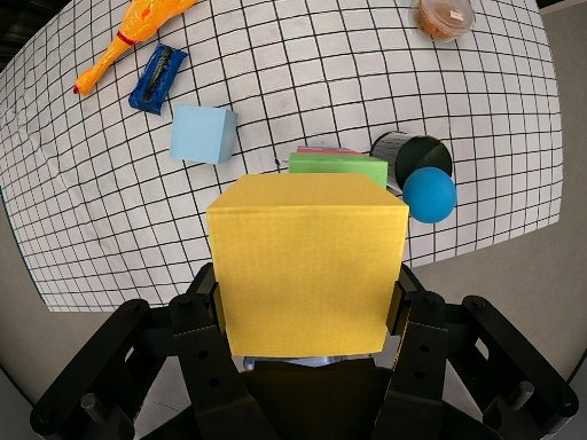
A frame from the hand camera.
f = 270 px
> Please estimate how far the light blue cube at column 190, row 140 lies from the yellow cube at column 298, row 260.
277 millimetres
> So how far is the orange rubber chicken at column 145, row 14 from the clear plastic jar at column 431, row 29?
418 millimetres
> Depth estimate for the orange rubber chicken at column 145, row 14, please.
257 millimetres
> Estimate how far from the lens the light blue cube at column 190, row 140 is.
307 millimetres
